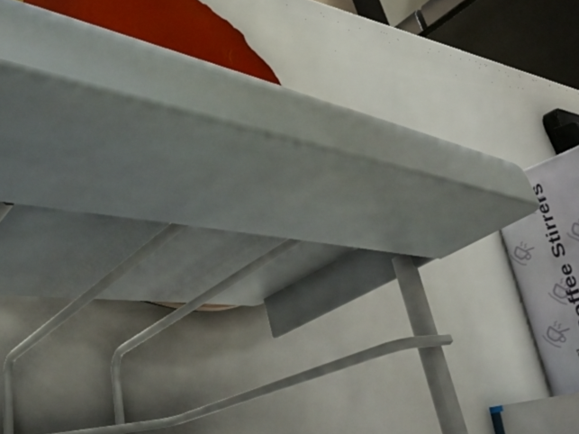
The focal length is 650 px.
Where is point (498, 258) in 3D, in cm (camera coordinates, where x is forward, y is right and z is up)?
(40.9, 12.8, -2.5)

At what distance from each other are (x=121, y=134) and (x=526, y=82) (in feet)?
1.810

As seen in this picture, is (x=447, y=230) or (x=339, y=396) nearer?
(x=447, y=230)

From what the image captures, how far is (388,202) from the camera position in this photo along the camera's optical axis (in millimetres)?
127

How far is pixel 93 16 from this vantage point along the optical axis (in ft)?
0.797

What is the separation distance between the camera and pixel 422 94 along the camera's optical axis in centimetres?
43.4

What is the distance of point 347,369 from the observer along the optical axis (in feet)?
0.923

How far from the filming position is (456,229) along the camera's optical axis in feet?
0.491

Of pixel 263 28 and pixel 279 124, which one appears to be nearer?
pixel 279 124

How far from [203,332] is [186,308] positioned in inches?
2.43

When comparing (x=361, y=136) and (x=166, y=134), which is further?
(x=361, y=136)

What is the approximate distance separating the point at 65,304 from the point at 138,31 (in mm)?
116

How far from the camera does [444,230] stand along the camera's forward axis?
0.487 ft

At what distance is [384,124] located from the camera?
0.118m

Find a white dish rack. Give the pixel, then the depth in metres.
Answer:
(316, 192), 0.115 metres

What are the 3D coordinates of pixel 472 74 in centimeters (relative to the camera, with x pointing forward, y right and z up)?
(50.4, 14.0, 11.0)

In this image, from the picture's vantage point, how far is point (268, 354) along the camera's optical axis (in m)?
0.255

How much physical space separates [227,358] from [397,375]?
3.76 inches
